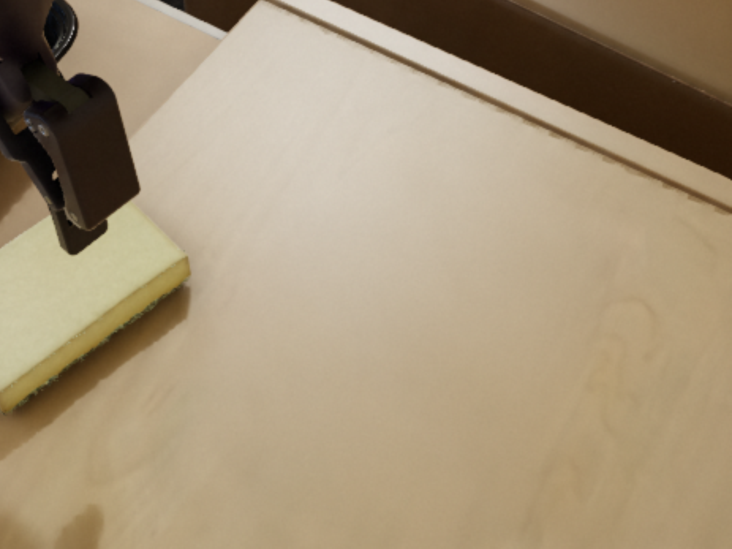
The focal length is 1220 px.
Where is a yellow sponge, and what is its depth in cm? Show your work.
Pixel: (38, 283)
Edges: (17, 236), (99, 346)
Span in pixels = √((99 - 17)² + (346 - 236)²) = 137 px
Actual span ≈ 6.9 cm
Depth = focal length × actual span / span in pixels = 1220 × 6.9 / 137 = 61.4 cm
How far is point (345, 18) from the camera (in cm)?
70.6
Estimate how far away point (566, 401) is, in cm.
56.4
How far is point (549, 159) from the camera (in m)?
0.65
